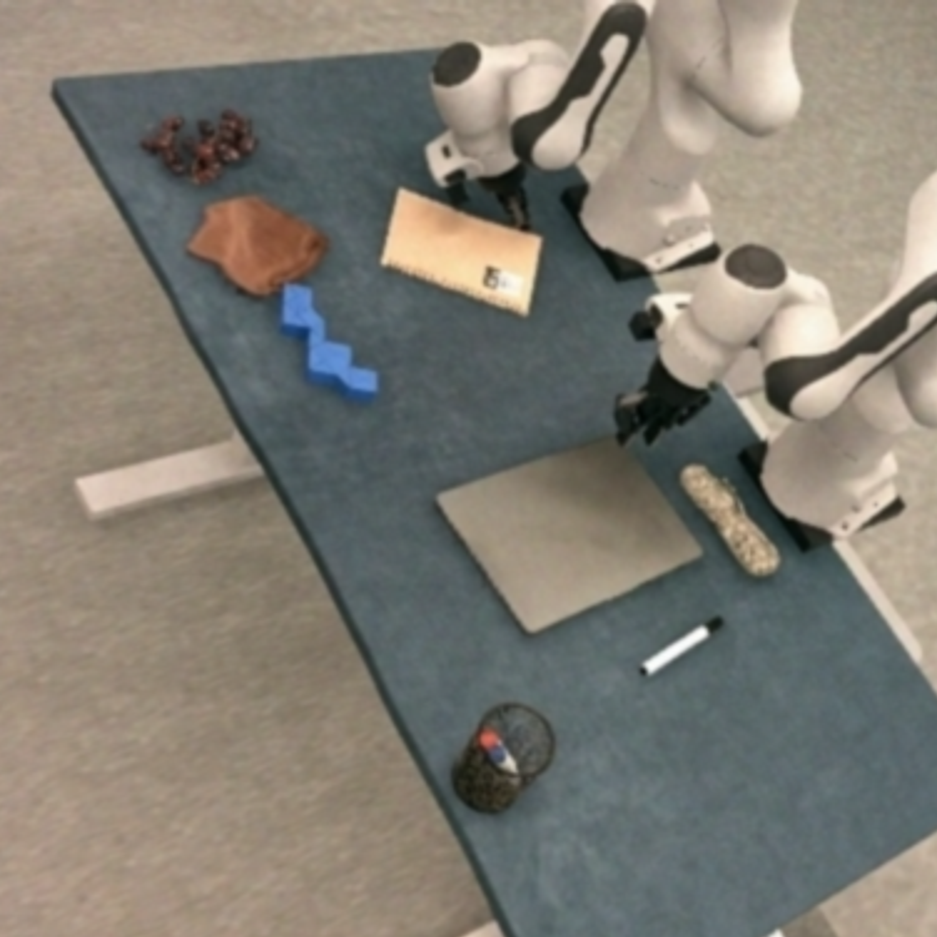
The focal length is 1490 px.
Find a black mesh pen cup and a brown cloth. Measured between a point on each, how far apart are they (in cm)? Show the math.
Black mesh pen cup: pixel (472, 776), depth ≈ 159.9 cm
Brown cloth: pixel (277, 255), depth ≈ 193.8 cm
Gap across the image ≈ 68.2 cm
Depth gap = 193.8 - 159.9 = 33.9 cm
Straight-line distance = √(gap across the image² + depth gap²) = √(68.2² + 33.9²) = 76.2 cm
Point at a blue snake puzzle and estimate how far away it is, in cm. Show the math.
Location: (295, 317)
Opposite edges: (279, 299), (359, 401)
Size in the image = √((359 - 279)² + (401 - 299)²) = 130 px
Real size ≈ 17.1 cm
Depth = focal length × real size / size in the image = 1490 × 17.1 / 130 = 196.0 cm
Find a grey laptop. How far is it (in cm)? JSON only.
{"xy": [571, 507], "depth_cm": 191.4}
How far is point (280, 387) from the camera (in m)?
1.846
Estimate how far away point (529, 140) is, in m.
1.857
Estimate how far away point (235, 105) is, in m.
2.091
